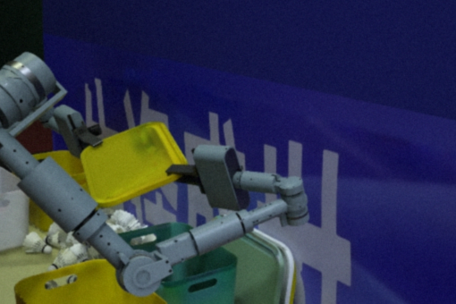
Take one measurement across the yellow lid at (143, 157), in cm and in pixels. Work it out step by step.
True size: about 22.8 cm
Edge pixels: (86, 181), (176, 144)
Size in pixels = sqrt((176 - 86)^2 + (181 - 144)^2) = 97 px
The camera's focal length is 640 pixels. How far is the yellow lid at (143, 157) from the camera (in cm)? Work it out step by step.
Depth = focal length * true size / size in pixels = 640 * 22.8 / 97 = 150.4 cm
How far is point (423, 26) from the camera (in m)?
1.154
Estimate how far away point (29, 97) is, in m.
1.113
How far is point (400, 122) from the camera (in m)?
1.204
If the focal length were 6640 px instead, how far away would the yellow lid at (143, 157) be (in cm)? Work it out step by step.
Depth = focal length * true size / size in pixels = 6640 * 22.8 / 97 = 1560.7 cm
